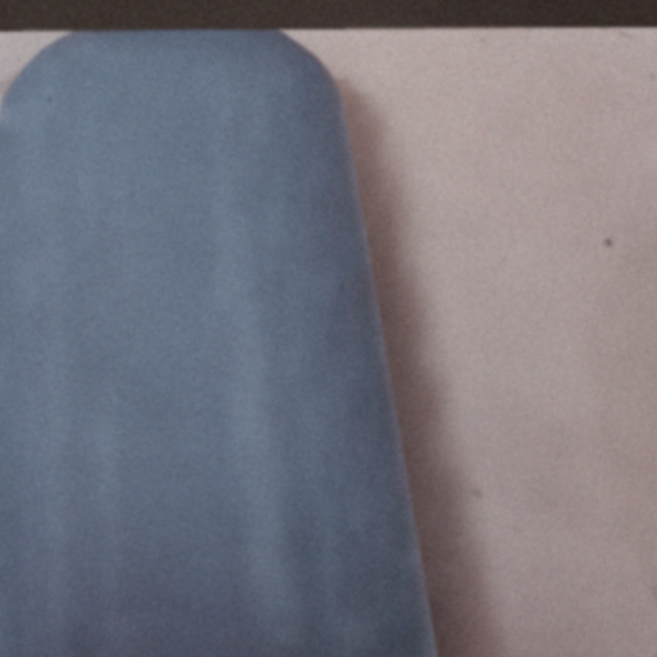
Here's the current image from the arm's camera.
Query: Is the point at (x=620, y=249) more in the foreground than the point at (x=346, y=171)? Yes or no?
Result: No.
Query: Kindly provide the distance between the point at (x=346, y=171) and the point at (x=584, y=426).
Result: Just about 59 millimetres.
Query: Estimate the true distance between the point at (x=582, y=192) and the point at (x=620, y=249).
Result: Estimated: 14 millimetres.
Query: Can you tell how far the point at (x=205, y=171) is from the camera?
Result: Maybe 161 millimetres.
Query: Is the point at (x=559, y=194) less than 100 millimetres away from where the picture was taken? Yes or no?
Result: No.
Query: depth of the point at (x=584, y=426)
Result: 182 millimetres from the camera.
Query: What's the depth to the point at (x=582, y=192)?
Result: The depth is 206 millimetres.
